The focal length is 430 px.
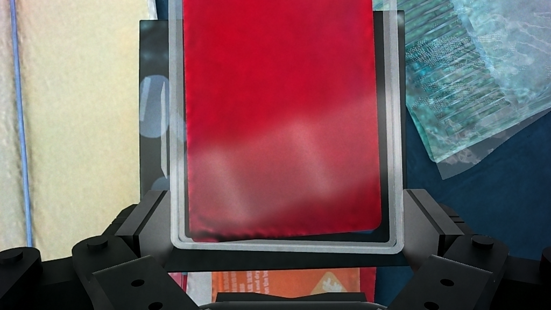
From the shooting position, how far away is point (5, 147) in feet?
1.063

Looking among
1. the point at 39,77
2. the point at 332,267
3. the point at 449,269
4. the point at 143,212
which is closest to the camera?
the point at 449,269

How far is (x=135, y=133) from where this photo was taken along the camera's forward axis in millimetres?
309

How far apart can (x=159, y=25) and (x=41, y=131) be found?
0.643 feet

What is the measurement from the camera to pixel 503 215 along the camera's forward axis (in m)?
0.319

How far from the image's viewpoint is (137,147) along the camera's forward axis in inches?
12.11

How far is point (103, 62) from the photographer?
320 mm

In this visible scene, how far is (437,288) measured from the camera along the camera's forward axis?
81mm

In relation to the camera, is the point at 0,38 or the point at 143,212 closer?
the point at 143,212

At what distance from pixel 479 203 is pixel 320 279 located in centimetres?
14.6

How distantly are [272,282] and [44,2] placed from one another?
0.267 m

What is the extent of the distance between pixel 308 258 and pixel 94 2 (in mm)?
264

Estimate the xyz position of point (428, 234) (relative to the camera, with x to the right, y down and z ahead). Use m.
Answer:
(0.043, 0.023, 0.123)

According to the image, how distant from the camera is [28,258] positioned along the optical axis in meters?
0.102

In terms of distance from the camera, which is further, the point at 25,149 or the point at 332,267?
the point at 25,149

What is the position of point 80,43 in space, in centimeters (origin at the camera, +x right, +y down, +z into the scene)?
(-14.5, -8.3, 32.4)

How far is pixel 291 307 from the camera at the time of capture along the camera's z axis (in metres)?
0.085
